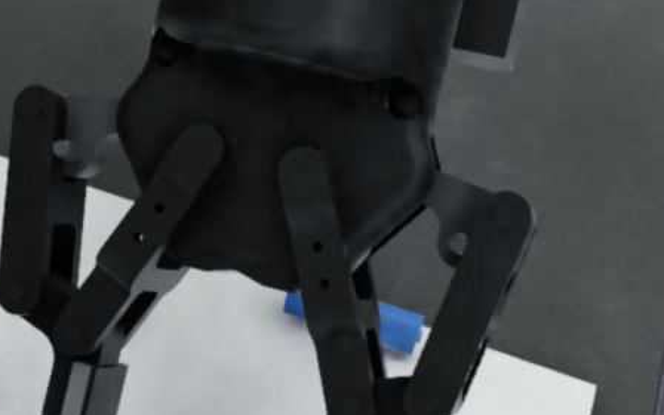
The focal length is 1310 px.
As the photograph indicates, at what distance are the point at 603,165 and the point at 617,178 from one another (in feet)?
0.035

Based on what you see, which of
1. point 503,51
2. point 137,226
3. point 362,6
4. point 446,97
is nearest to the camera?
point 362,6

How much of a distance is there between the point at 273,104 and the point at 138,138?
0.036 meters

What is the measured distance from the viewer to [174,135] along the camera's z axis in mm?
329

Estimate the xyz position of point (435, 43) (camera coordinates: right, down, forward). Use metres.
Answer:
(0.025, -0.039, 0.317)

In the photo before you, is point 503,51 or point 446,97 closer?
point 503,51

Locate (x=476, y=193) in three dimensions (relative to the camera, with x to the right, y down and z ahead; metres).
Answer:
(0.035, -0.003, 0.319)

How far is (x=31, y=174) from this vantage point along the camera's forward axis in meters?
0.336

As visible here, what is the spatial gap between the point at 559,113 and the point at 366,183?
0.342 m

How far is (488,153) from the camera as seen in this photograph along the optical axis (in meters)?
0.601

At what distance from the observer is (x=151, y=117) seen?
331mm

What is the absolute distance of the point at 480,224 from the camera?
0.310 meters

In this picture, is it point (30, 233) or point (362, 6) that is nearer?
point (362, 6)

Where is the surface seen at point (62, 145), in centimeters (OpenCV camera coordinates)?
(-6.9, -1.6, 33.4)

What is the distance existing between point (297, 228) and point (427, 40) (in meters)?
0.055

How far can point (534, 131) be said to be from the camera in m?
0.624

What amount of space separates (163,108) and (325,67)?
0.048 metres

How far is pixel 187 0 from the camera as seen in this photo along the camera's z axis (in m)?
0.310

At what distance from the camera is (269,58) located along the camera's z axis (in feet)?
1.031

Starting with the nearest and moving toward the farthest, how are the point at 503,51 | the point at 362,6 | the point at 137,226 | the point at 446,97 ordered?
the point at 362,6
the point at 137,226
the point at 503,51
the point at 446,97

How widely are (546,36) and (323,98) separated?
0.404m

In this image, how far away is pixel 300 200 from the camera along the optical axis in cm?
31.2
